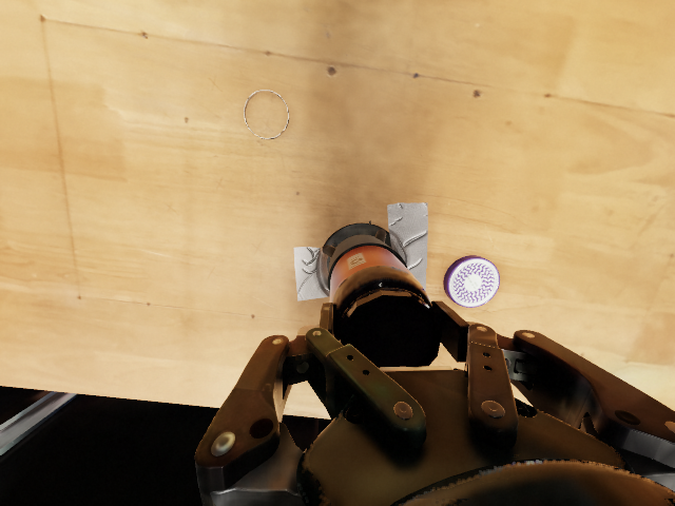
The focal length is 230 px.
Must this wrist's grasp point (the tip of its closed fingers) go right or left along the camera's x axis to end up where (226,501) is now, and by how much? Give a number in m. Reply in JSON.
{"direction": "left", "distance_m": 0.058}

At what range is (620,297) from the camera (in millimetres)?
298

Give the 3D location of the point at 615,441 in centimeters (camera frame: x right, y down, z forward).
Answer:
(7.9, 5.4, 6.5)

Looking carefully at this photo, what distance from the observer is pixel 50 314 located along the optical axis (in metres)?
0.298

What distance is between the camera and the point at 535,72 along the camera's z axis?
24.6 cm

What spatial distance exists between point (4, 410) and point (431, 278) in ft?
2.424

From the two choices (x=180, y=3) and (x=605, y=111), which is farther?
(x=605, y=111)

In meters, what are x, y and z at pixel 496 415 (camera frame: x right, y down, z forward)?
(0.043, 0.045, 0.062)

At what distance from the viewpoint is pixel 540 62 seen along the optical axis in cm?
24.4

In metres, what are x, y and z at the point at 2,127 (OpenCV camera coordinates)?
(-0.372, -0.140, 0.253)

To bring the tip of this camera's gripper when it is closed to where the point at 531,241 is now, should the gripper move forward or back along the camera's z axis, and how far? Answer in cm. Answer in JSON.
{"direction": "forward", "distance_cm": 11.5}

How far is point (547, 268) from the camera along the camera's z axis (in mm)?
289

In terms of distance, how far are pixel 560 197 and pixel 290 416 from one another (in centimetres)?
75.3

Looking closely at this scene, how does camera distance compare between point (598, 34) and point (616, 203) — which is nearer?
point (598, 34)

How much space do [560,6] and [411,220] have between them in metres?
0.258

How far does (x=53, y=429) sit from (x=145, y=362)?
0.424 meters

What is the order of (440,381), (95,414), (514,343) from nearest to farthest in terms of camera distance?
(440,381)
(514,343)
(95,414)

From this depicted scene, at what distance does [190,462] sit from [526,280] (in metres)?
0.701

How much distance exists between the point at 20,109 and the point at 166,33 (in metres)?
0.184

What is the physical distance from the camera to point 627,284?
0.294 meters

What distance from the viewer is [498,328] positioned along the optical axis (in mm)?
306

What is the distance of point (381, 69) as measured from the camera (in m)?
0.244

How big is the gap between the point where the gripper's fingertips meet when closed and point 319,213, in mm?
149

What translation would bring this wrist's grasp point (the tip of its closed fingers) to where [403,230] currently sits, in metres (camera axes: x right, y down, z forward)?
(0.050, -0.069, 0.111)

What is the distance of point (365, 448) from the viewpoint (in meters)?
0.062

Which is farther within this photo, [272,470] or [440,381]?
[440,381]

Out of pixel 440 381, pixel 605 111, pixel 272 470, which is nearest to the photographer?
pixel 272 470
